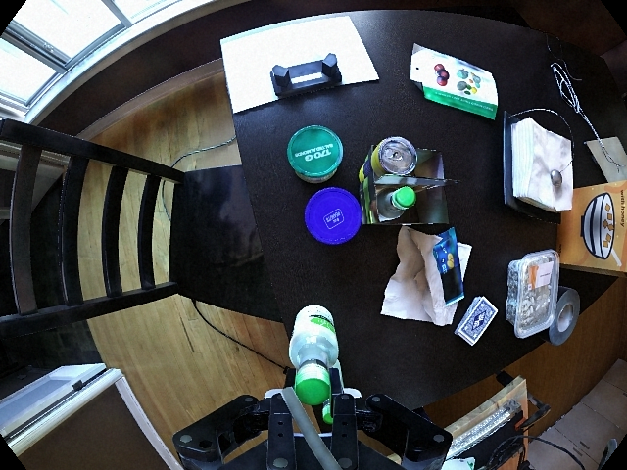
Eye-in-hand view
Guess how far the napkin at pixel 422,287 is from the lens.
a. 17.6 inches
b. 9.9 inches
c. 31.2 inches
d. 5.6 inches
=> a
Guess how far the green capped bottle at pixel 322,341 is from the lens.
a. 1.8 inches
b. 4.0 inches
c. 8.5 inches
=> c
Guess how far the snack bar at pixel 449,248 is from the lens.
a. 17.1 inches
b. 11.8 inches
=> a
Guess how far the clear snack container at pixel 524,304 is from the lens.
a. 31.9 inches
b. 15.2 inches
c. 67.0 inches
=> b
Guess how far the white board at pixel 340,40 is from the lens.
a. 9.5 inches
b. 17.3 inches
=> b
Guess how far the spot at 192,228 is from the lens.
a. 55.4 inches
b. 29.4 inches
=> b
